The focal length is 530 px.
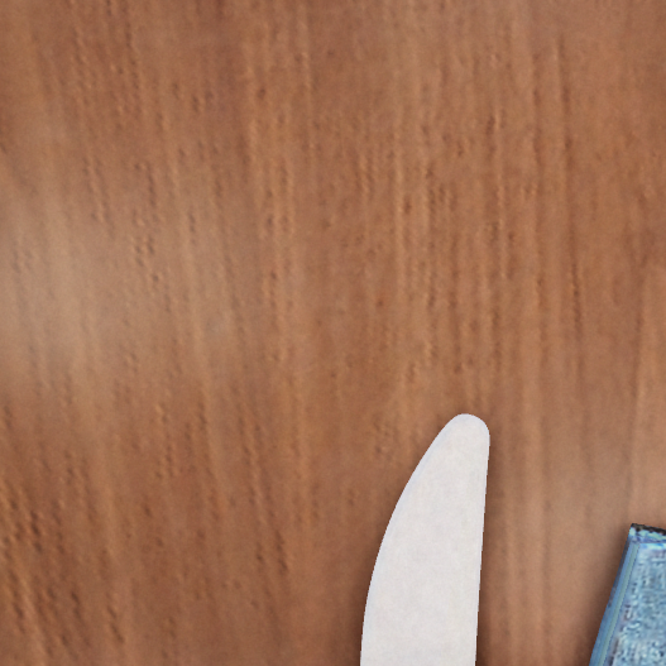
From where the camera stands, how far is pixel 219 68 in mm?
134

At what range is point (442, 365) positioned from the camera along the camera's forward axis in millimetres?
123

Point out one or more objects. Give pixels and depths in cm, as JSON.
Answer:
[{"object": "toy knife", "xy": [434, 616], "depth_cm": 11.6}]

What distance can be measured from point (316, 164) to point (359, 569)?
0.316 ft

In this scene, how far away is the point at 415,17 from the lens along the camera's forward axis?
12.9cm

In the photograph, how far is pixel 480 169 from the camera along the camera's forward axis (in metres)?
0.125

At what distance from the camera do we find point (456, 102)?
0.126 metres

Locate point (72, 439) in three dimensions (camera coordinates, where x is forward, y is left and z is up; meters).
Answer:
(0.133, 0.061, -0.026)

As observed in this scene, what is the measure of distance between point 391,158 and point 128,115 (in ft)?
0.209

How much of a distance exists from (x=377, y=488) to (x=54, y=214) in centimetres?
10.1

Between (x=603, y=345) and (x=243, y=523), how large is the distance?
9.5cm

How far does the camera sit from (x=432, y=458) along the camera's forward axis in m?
0.119

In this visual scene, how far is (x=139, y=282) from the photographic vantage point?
0.133m

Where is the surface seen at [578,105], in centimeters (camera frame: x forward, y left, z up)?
(12.3, -5.8, 5.3)

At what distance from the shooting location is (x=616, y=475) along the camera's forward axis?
4.61 inches
